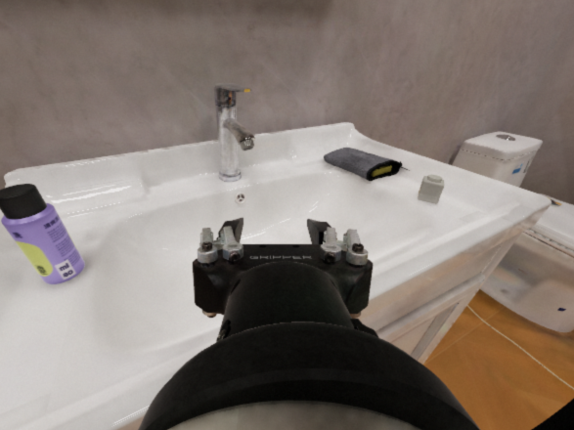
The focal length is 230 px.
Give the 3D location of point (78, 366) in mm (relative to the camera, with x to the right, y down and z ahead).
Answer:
(-188, 136, 191)

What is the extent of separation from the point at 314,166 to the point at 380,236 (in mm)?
244

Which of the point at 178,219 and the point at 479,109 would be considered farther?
the point at 479,109

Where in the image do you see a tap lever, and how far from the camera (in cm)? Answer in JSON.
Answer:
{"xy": [221, 92], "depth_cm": 41.8}

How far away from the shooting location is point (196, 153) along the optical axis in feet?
1.677

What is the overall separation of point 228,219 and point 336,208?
0.853ft

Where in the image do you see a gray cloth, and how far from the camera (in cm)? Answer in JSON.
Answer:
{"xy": [350, 162], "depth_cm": 57.3}

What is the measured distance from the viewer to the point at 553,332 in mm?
1133

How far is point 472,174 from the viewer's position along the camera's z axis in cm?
49.5

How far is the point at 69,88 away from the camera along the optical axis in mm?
373

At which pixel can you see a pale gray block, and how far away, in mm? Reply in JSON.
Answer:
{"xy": [428, 193], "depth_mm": 462}

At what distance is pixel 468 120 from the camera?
3.610 feet

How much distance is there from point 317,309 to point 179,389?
0.135 feet

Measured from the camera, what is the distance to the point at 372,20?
623 millimetres

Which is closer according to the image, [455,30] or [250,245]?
[250,245]

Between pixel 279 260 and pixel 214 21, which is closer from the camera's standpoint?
pixel 279 260

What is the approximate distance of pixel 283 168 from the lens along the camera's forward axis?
598mm

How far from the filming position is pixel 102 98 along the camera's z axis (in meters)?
0.404

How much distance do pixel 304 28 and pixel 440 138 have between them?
79.2cm

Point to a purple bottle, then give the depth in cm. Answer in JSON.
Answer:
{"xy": [56, 257], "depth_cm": 24.6}

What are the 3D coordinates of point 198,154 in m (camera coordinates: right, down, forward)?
(-0.209, -0.137, 0.514)
